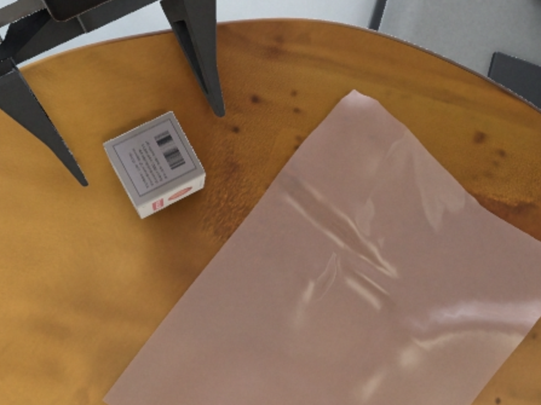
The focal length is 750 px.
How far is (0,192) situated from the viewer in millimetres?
465

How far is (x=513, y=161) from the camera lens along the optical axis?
1.659 ft

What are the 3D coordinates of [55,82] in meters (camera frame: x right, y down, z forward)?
(-0.136, -0.076, 0.481)

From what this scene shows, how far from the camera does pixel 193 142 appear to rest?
1.587ft

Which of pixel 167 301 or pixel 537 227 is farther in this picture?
pixel 537 227

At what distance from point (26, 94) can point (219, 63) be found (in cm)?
14.6

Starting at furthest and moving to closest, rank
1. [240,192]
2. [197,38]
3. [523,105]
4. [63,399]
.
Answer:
1. [523,105]
2. [240,192]
3. [63,399]
4. [197,38]

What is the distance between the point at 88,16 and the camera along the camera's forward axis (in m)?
0.386

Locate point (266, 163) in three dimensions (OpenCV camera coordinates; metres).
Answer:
(-0.002, -0.025, 0.486)

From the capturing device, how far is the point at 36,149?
47.2 cm

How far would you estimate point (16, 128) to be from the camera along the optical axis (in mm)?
473

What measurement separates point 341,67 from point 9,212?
0.764 feet

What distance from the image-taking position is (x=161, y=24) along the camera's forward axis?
42.58 inches

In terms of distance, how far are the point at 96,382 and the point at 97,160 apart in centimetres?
13.7

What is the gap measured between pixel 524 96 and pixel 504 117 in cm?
43.0

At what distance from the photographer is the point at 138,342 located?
0.457 m

